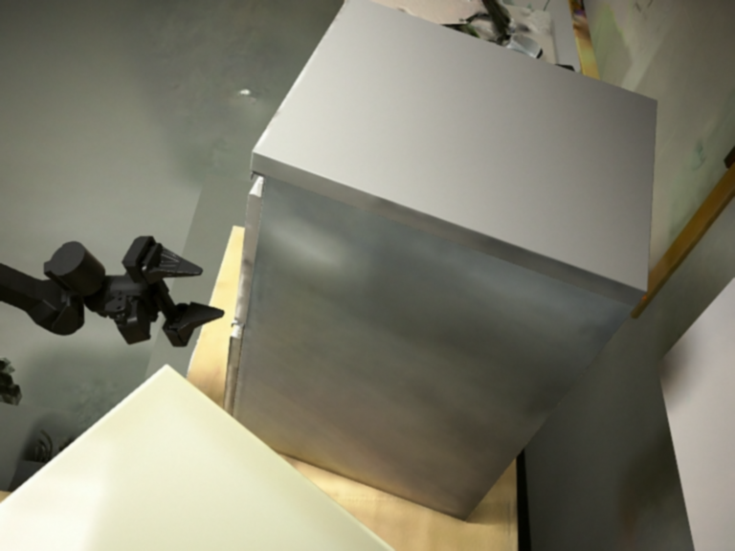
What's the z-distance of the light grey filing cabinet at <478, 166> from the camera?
0.92 metres
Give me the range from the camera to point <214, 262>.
2.73 metres
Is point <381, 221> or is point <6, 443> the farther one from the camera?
point <6, 443>
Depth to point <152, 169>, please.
2.96 metres
